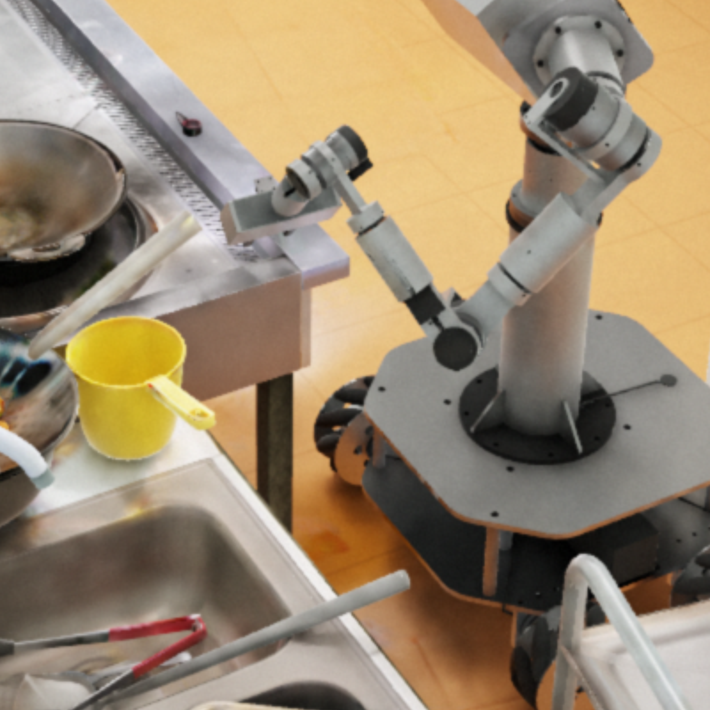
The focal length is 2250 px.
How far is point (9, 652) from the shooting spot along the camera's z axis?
2.70 meters

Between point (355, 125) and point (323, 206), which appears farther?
point (355, 125)

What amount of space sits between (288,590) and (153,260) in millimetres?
434

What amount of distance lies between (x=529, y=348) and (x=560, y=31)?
0.71m

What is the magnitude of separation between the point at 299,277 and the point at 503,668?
855 millimetres

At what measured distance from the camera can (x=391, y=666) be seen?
2573mm

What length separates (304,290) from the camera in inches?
119.83

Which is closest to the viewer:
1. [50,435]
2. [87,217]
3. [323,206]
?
[50,435]

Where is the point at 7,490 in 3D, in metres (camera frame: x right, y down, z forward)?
(-0.403, 0.157, 2.645)

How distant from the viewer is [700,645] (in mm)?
2541

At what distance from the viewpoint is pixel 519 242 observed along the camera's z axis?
2774 mm

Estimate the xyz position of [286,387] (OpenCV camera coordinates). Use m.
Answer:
(-0.095, 0.045, 3.136)

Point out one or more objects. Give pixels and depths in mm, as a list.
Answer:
- yellow scoop (148, 409): 2789 mm

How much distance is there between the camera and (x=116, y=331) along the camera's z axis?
2.87 metres

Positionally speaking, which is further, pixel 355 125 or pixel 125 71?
pixel 355 125

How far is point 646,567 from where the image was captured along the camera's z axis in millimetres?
3505

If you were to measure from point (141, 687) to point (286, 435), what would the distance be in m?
0.63

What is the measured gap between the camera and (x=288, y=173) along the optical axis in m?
2.73
